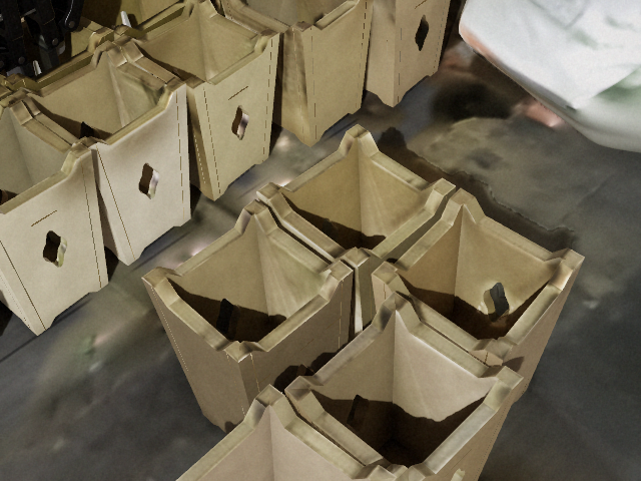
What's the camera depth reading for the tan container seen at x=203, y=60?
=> 82.9 cm.
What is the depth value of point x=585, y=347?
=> 70.2 cm.
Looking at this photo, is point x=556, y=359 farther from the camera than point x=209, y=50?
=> Nope.
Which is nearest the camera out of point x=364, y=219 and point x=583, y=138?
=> Point x=364, y=219.
